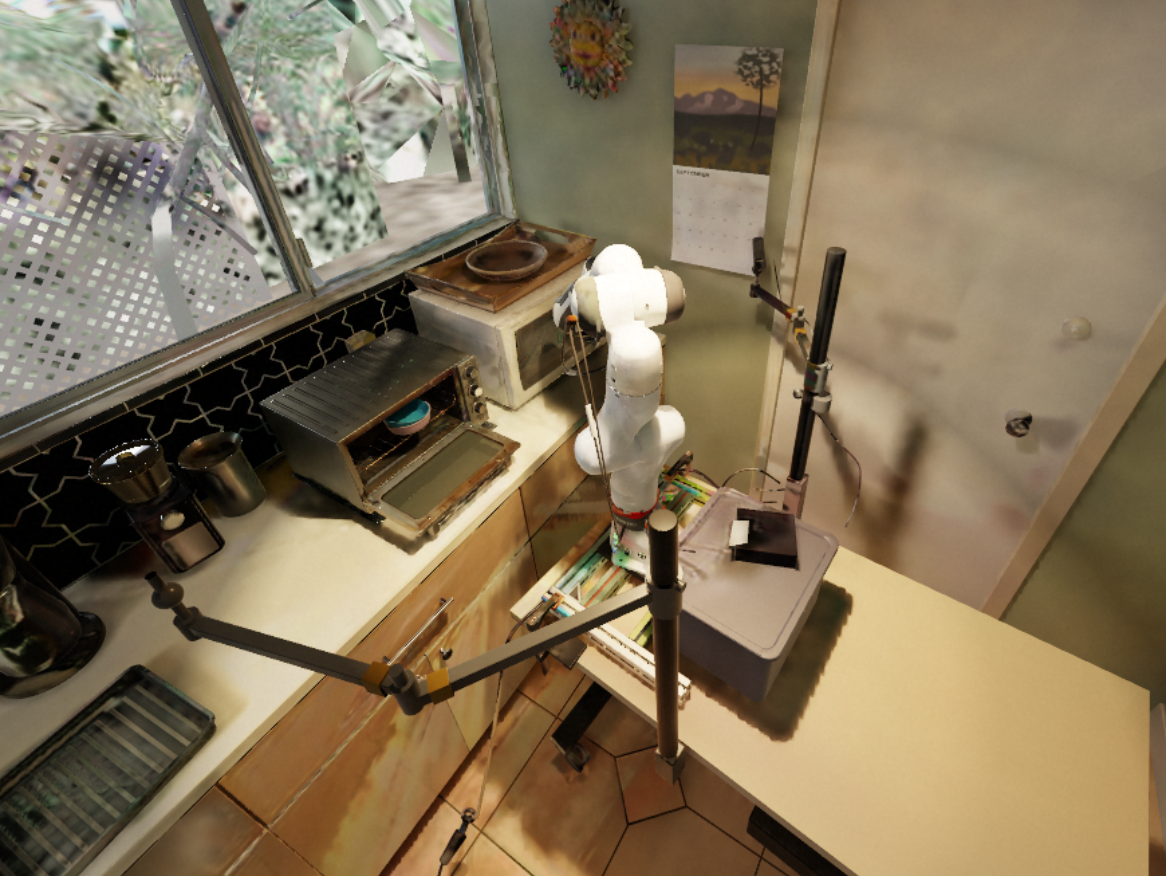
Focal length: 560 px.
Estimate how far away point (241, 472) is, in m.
1.347
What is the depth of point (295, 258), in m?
1.517
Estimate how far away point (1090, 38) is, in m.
1.107
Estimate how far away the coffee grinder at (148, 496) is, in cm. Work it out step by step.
True size ≈ 30.5 cm
Edge pixels: (115, 446), (195, 564)
Size in the image = √((195 − 115)² + (564 − 446)²) = 143 px
Depth = focal length × true size / size in the image = 560 × 30.5 / 143 = 119.4 cm
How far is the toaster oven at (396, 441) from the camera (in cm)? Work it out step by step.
True size ≈ 49.9 cm
Edge pixels: (312, 487), (483, 394)
Size in the image = √((483 − 312)² + (487 − 394)²) = 195 px
Depth = focal length × true size / size in the image = 560 × 49.9 / 195 = 143.3 cm
